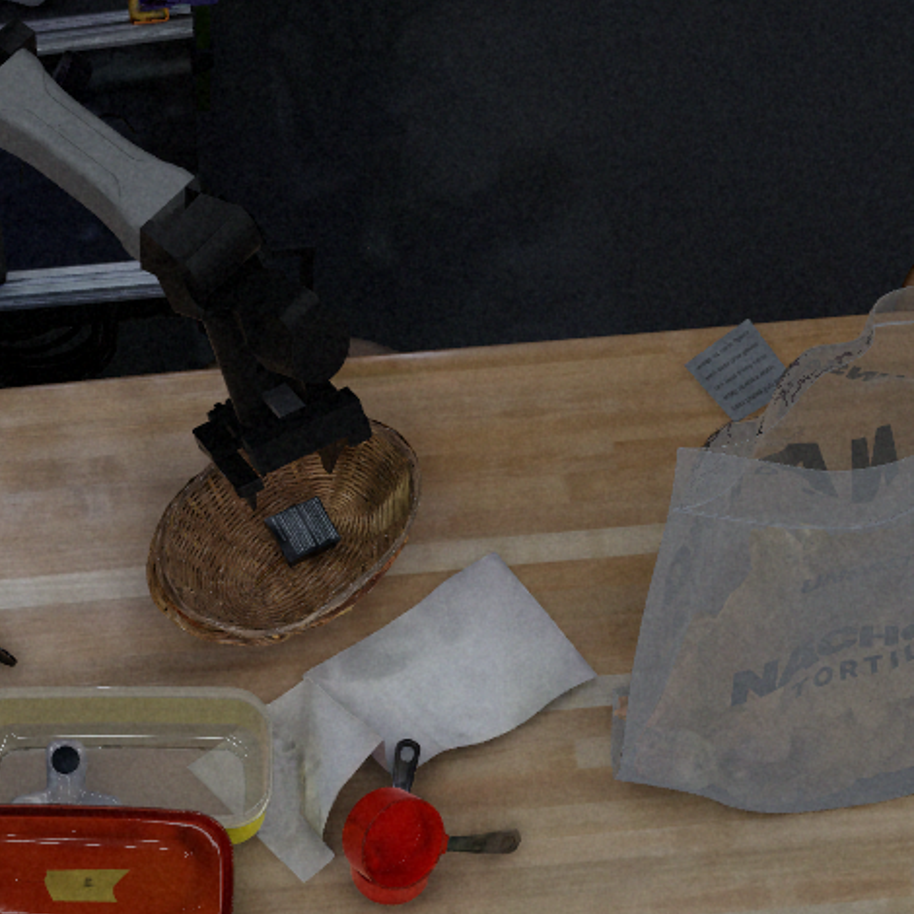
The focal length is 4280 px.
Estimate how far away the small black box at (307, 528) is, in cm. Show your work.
True size ≈ 4.8 cm
Edges: (277, 544), (330, 517)
Size in the image = √((330 − 277)² + (544 − 517)²) = 59 px
Distance = focal length × true size ÷ size in the image = 4280 × 4.8 ÷ 59 = 348.2 cm
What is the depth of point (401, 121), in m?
4.81
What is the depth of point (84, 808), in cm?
323.8
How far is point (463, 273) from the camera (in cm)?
471.2
